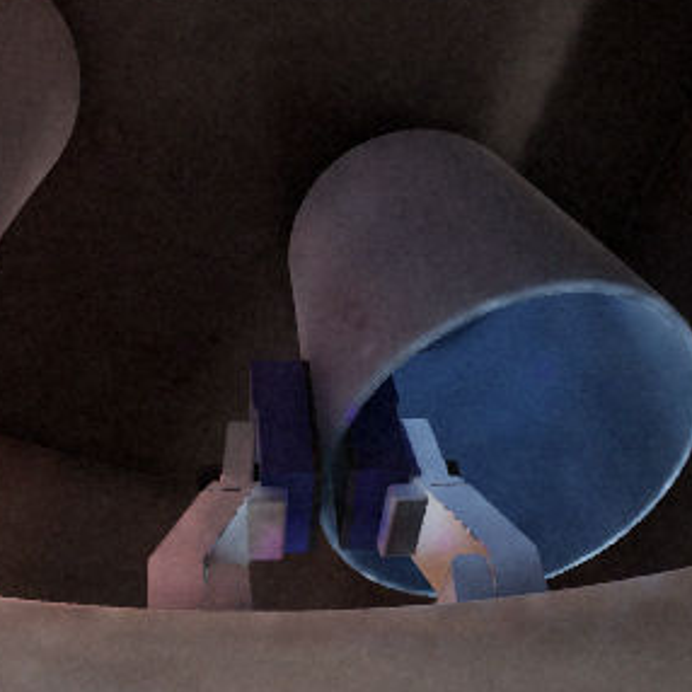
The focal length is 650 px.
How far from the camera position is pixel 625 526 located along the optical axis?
13.5cm

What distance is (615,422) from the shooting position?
0.488ft

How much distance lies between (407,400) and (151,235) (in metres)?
0.095

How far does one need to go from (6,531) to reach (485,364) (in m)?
0.171

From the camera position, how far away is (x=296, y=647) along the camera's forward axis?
0.066 m

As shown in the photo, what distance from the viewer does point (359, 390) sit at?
0.102 m

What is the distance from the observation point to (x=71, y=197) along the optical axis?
0.605ft

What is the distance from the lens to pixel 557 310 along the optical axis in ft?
0.591

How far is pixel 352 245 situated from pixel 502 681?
94mm

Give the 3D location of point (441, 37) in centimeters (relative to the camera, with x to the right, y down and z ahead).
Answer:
(3.1, -9.0, 17.6)

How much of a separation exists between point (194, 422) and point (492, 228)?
16.0 cm

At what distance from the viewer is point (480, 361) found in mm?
203

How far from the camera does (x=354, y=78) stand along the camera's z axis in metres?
0.179

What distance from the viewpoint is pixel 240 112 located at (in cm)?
18.0

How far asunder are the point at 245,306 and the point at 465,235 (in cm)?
11.6

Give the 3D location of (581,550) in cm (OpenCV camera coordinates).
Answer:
(5.6, 4.7, 13.9)

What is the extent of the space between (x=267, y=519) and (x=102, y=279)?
13.2 centimetres

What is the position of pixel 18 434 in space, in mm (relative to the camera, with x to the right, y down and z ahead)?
(-129, 37, 232)
